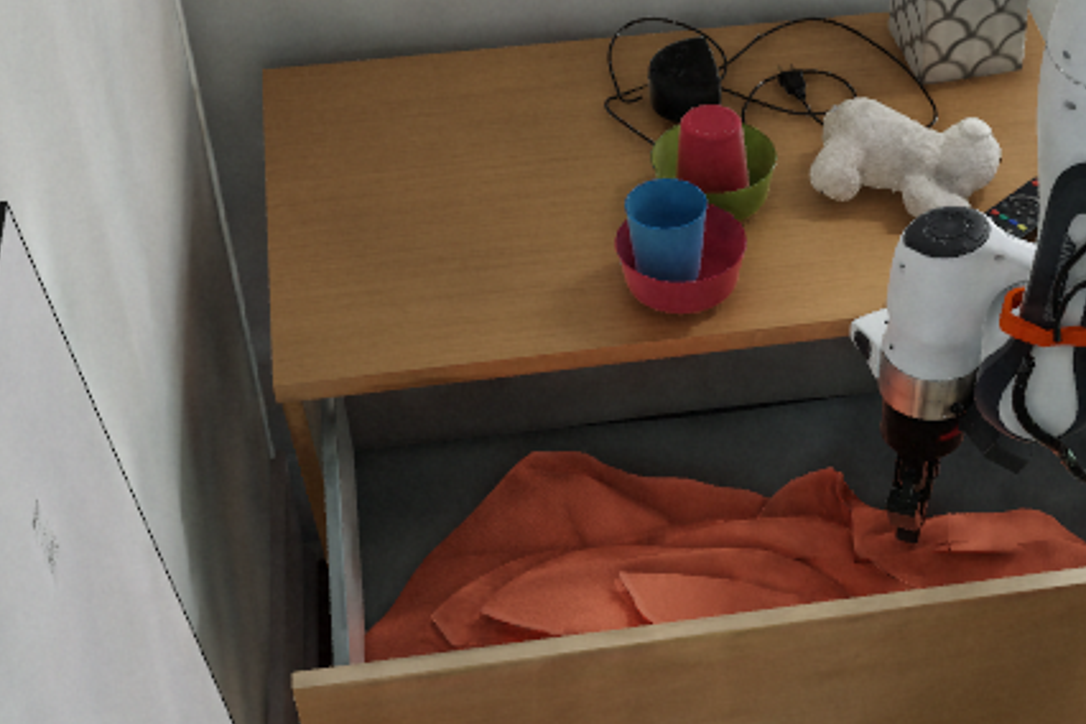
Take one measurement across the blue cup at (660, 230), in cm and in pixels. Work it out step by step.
Real size ≈ 6.5 cm
Edge pixels: (629, 230), (703, 230)
Apparent size = 703 - 629 = 74 px
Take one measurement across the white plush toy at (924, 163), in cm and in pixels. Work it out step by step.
Real size ≈ 16.3 cm
Edge pixels: (823, 144), (993, 176)
Apparent size = sqrt((993 - 823)^2 + (176 - 144)^2) = 173 px
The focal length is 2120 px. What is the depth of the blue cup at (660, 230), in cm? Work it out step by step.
Depth = focal length * real size / apparent size = 2120 * 6.5 / 74 = 186.2 cm
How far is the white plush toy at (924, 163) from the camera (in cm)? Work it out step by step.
Depth = focal length * real size / apparent size = 2120 * 16.3 / 173 = 199.7 cm
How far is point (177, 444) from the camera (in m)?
1.860
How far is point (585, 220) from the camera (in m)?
1.994
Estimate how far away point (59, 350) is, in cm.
129.3
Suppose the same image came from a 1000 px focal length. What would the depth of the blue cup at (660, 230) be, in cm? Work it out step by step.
Depth = focal length * real size / apparent size = 1000 * 6.5 / 74 = 87.8 cm
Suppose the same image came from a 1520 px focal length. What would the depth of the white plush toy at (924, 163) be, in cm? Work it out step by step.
Depth = focal length * real size / apparent size = 1520 * 16.3 / 173 = 143.2 cm
